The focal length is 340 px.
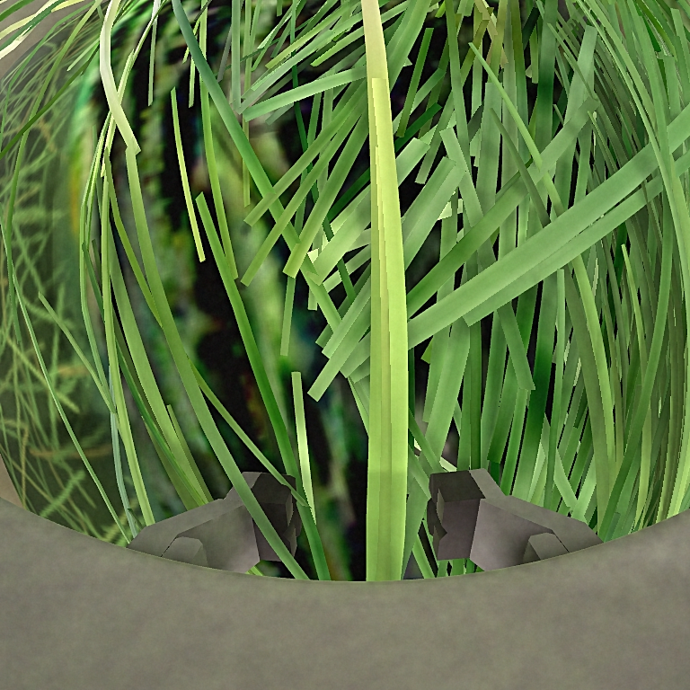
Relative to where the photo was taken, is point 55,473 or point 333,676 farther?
point 55,473

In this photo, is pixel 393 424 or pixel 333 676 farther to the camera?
pixel 393 424

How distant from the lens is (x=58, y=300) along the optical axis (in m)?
0.080

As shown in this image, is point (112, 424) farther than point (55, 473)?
No

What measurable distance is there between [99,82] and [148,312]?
9.4 centimetres

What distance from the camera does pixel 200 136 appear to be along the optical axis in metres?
0.086

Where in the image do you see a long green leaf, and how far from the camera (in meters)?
(386, 371), 0.080 meters

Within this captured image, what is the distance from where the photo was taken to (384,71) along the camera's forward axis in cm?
7.1

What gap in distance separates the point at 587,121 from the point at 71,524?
222mm

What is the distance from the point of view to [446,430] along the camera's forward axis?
8.6cm

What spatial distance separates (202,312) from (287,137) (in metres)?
0.059

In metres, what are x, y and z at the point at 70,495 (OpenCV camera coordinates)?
(-0.102, 0.056, 0.091)

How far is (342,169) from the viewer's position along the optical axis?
0.262ft

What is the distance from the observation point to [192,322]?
0.087m

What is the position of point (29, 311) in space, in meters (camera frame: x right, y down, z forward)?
(-0.106, -0.011, 0.081)

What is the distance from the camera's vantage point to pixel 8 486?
10.4cm

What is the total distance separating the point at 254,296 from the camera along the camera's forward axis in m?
0.090

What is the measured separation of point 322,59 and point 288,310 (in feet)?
0.273
